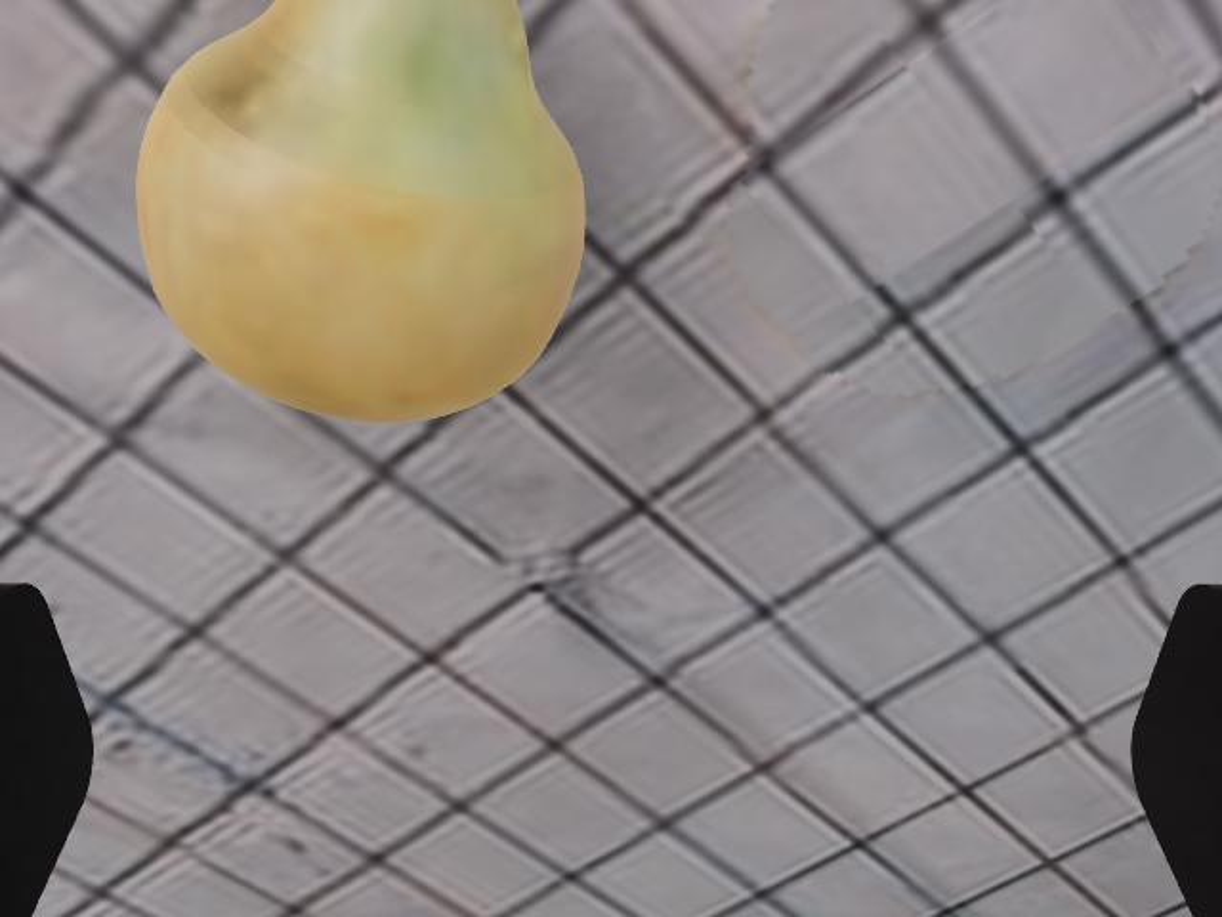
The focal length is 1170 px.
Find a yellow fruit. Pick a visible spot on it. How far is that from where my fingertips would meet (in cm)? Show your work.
Where the fingertips would meet: pixel (612, 615), depth ≈ 9.6 cm
Yellow fruit: pixel (415, 144), depth ≈ 16.9 cm
Forward = object depth - fingertip depth = 16.9 - 9.6 = 7.3 cm
Right of the fingertips ≈ -2.8 cm
Down from the fingertips ≈ -5.8 cm
Distance = √(forward² + right² + down²) = √(7.3² + (-2.8)² + (-5.8)²) = 9.7 cm
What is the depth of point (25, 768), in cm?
8.5
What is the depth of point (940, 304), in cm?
25.2
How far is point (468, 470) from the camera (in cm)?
27.7
